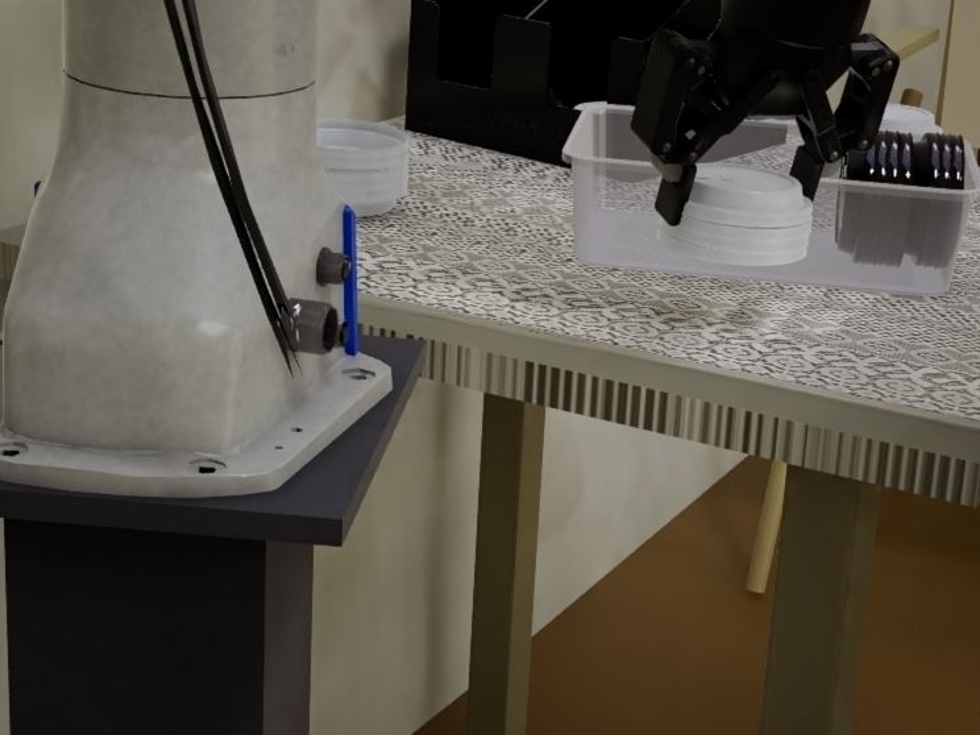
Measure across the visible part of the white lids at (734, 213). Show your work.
True size ≈ 7.2 cm
Opposite edges: (683, 206), (811, 225)
Size in pixels = √((811 - 683)² + (225 - 206)²) = 129 px
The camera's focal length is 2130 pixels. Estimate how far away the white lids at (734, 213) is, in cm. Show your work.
Distance from the camera = focal length × true size / size in pixels = 2130 × 7.2 / 129 = 118.9 cm
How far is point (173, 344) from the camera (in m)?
0.860
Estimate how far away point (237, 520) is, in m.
0.846
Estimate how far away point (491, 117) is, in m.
1.523
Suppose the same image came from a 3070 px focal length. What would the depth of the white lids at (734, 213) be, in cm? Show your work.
Distance from the camera = focal length × true size / size in pixels = 3070 × 7.2 / 129 = 171.3 cm
